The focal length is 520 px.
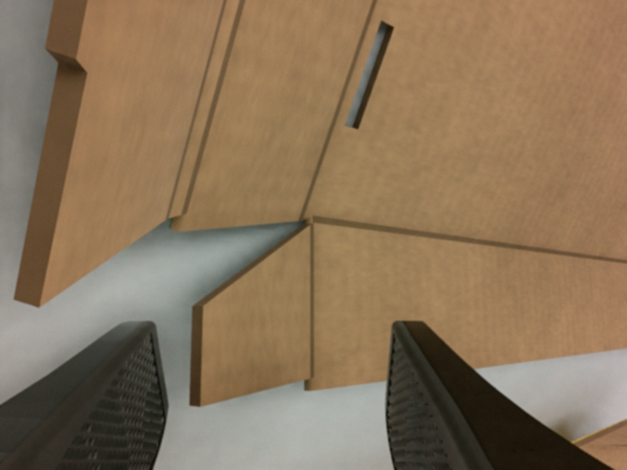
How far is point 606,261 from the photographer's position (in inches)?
9.68

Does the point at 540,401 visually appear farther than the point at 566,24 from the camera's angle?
Yes

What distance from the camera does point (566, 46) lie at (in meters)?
0.16

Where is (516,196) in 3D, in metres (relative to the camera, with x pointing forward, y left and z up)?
(0.181, -0.070, 0.013)

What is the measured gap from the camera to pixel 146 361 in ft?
0.30

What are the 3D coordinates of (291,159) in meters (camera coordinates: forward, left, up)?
(0.115, 0.005, 0.017)

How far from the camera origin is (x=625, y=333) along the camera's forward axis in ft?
0.82

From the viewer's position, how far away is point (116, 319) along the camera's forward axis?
0.12 meters

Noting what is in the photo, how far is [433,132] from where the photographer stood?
144 mm

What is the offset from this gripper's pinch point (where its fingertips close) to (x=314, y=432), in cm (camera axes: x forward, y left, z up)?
(7.4, -0.8, -4.0)

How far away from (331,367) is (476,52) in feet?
0.30

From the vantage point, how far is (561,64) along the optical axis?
0.539 feet

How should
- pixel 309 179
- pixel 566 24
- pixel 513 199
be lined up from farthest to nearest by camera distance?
pixel 513 199, pixel 566 24, pixel 309 179

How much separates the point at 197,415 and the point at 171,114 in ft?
0.32

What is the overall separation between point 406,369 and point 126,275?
0.06 metres

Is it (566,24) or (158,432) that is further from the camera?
(566,24)

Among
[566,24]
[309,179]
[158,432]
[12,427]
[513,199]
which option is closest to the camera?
[12,427]

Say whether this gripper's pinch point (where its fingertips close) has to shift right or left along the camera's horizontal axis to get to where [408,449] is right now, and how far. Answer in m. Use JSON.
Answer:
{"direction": "right", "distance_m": 0.023}

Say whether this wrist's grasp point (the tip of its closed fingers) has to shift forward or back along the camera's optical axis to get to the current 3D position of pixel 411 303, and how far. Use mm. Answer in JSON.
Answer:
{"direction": "forward", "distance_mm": 51}

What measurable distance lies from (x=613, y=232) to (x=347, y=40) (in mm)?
185

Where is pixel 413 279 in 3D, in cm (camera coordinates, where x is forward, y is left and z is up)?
(15.4, -3.0, -1.3)

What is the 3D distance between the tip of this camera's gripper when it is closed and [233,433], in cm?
6.3

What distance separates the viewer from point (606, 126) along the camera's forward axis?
196 millimetres

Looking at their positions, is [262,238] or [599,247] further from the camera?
[599,247]

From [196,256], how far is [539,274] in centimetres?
14.2

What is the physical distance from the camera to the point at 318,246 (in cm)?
13.2

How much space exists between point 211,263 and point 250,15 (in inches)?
2.32
